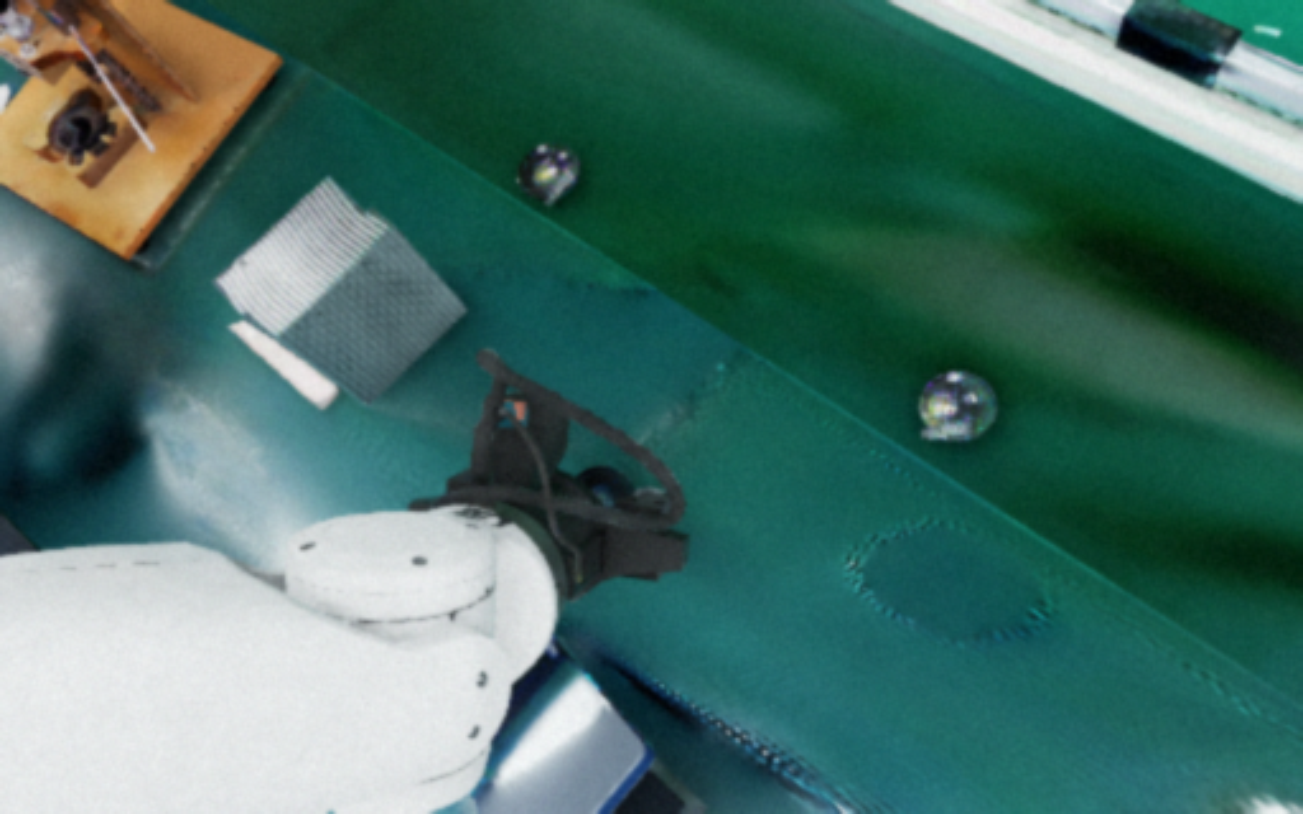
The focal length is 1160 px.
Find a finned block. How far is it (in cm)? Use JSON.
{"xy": [360, 286], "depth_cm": 66.7}
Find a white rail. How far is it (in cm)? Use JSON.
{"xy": [1245, 77], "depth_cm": 63.9}
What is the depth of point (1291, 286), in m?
0.663
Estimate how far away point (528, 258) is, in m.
0.771
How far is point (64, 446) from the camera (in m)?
0.794
